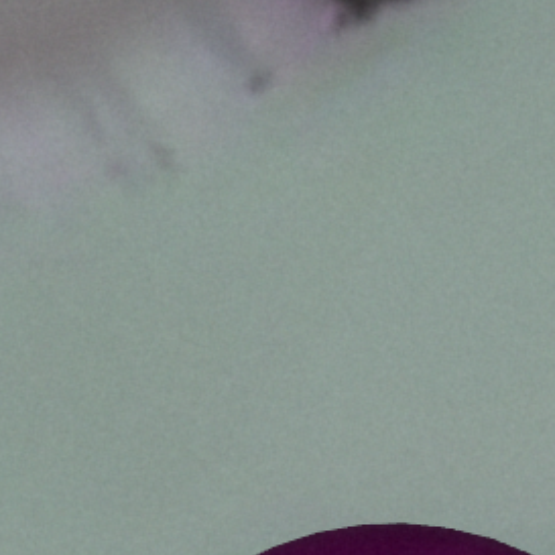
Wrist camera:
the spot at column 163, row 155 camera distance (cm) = 11.6
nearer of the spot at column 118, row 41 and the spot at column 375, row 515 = spot at column 118, row 41
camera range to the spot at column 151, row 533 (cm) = 13.8
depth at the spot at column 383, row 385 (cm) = 12.5
